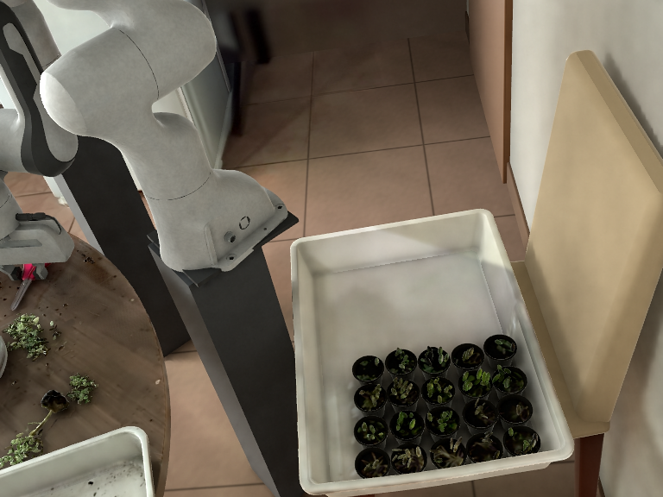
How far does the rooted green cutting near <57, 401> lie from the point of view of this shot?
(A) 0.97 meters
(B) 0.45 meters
A
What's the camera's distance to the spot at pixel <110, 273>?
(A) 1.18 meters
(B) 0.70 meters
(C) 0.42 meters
A
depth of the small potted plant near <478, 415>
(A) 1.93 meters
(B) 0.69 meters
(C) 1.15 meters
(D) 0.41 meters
C
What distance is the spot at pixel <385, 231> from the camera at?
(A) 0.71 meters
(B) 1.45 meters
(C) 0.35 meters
B
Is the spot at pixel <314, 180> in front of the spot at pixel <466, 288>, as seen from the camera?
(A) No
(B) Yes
A
